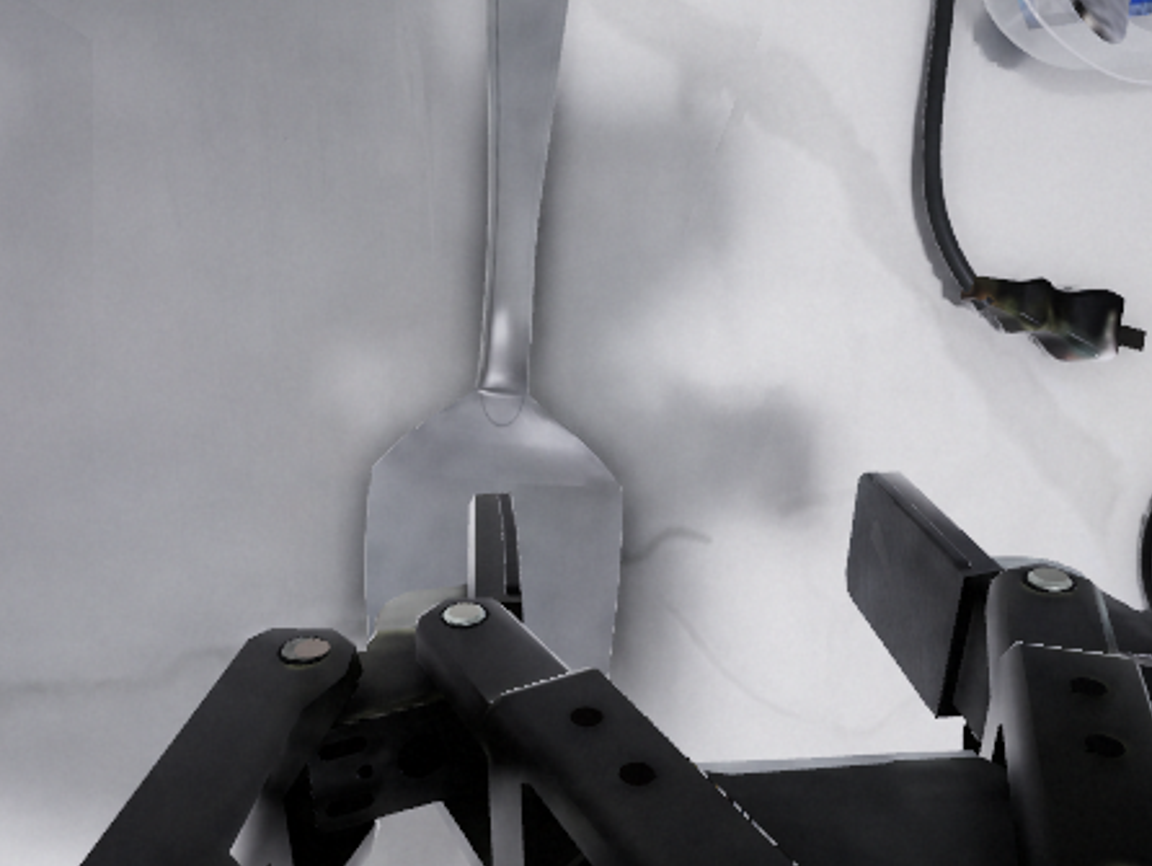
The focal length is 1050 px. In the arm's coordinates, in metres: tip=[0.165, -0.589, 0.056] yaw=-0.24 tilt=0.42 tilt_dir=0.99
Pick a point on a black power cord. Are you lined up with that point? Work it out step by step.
Black power cord: pixel (1088, 314)
Where the gripper would land: (533, 509)
Offset right in the image ~ 0.160 m
Offset up in the image ~ 0.047 m
Image right, in the arm's axes = (cos(yaw), sin(yaw)) = (cos(-0.24), sin(-0.24)) = (0.971, -0.238)
Image up, in the arm's axes = (-sin(yaw), cos(yaw)) = (0.238, 0.971)
Move = offset right * image right + offset up * image up = 0.160 * (0.971, -0.238) + 0.047 * (0.238, 0.971) = (0.167, 0.008) m
Goal = tip + move = (0.165, -0.589) + (0.167, 0.008) = (0.332, -0.581) m
Length of the move = sqrt(0.167**2 + 0.008**2) = 0.167 m
Lined up (within 0.02 m)? 0.167 >= 0.02, so no
